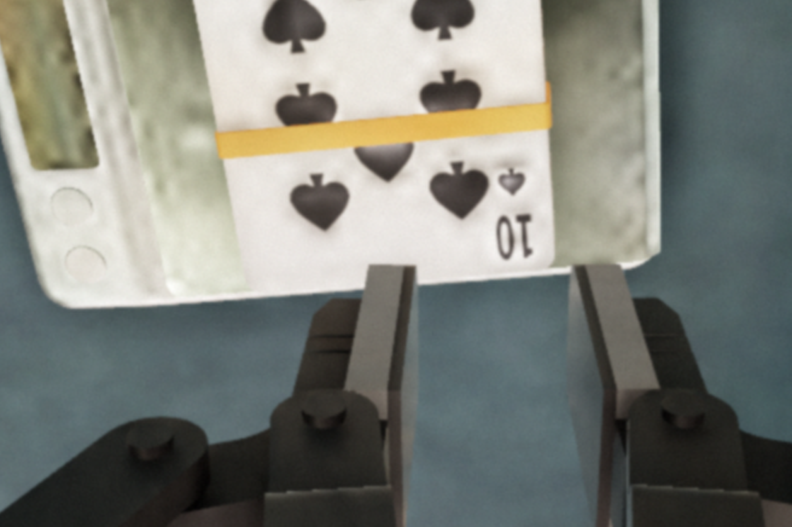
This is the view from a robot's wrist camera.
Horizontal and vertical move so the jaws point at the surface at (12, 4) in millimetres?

Needs 86 millimeters left and 30 millimeters up to point at the surface at (12, 4).

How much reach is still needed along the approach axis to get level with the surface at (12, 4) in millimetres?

74 millimeters more.

